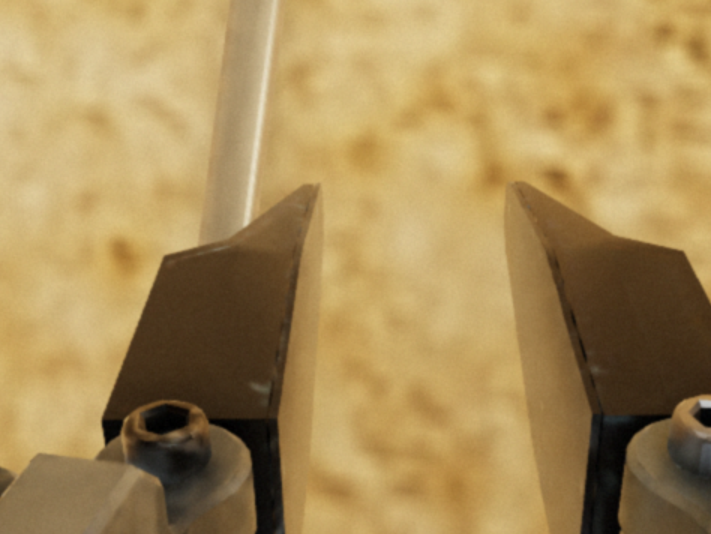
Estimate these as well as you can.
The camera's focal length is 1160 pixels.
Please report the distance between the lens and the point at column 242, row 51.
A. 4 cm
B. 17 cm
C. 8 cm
B. 17 cm
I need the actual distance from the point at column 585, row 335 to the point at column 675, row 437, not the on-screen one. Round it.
2 cm
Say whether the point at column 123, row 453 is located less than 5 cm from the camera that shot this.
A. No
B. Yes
A. No
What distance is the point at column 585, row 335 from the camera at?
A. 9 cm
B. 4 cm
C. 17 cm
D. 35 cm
A. 9 cm
